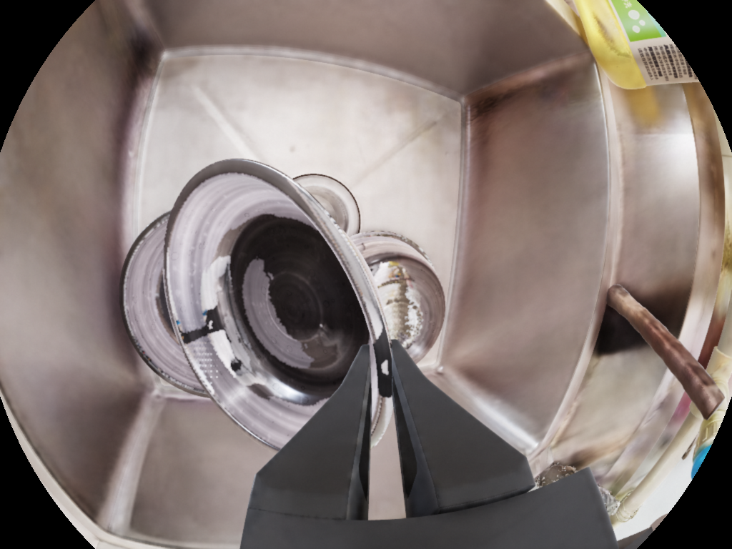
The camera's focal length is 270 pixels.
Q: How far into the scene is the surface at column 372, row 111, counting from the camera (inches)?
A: The camera is 11.5 inches from the surface at column 372, row 111.
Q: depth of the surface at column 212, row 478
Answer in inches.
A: The depth is 6.6 inches.
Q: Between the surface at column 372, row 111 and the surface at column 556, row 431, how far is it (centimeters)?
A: Looks like 47.3 centimeters.
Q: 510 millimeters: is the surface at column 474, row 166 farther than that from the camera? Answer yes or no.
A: No
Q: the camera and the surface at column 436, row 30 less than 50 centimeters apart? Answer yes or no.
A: Yes
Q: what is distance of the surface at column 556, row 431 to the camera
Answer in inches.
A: 9.3 inches or so.
